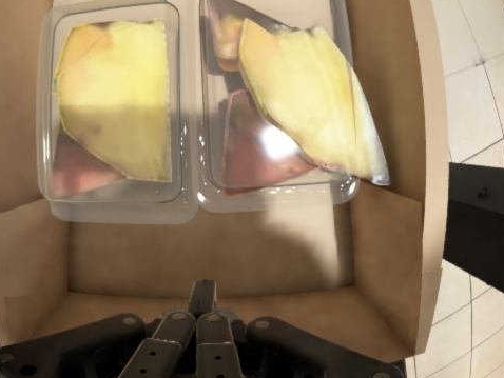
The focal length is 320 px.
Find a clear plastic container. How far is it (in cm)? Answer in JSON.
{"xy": [279, 108], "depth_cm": 14.3}
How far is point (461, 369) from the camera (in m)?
1.012
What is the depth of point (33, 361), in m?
0.070
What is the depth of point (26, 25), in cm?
16.4
